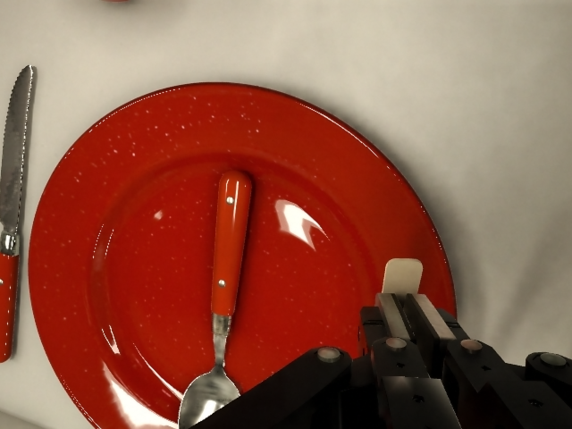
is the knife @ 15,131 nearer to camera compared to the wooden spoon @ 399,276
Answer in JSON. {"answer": false}
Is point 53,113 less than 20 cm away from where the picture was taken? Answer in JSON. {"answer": false}
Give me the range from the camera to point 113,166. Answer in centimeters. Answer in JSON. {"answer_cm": 26.5}
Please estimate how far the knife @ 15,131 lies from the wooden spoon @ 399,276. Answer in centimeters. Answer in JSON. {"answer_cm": 25.9}
